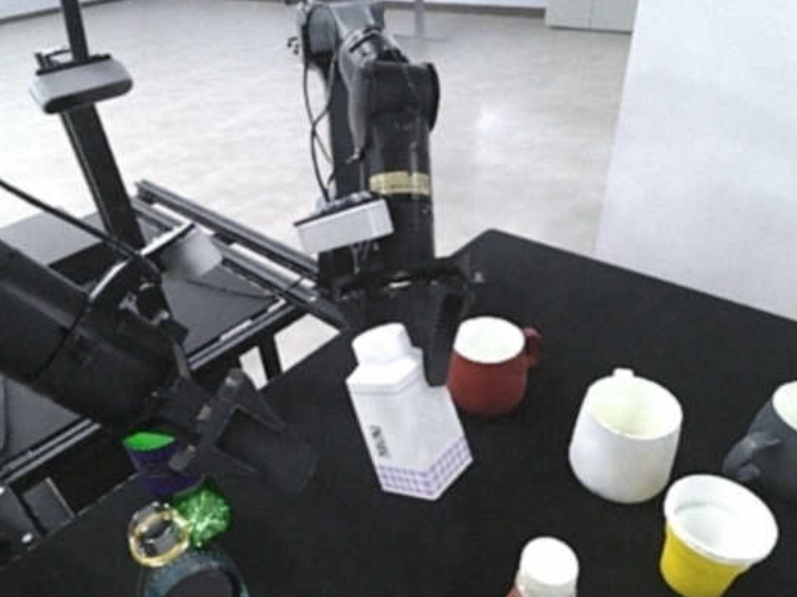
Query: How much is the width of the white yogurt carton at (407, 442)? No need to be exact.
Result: 0.07 metres.
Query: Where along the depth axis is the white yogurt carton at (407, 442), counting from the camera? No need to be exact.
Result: 0.42 metres.
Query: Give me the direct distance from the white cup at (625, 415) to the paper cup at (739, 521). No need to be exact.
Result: 0.15 metres.
